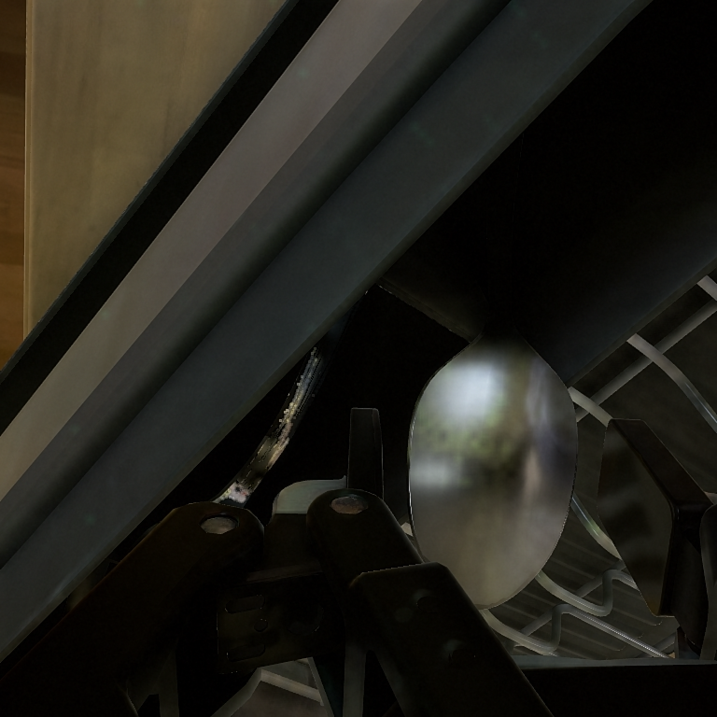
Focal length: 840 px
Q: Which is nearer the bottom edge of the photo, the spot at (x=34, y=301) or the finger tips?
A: the finger tips
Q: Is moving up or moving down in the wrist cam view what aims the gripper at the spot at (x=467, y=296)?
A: up
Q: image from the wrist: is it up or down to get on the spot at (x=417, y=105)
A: up
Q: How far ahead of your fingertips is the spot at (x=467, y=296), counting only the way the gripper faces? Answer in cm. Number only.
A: 2.3
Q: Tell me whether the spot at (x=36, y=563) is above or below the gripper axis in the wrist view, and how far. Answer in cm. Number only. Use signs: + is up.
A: -4.1
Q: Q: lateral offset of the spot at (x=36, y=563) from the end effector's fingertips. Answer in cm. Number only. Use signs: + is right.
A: -10.5
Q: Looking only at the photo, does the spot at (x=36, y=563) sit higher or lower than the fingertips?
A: lower
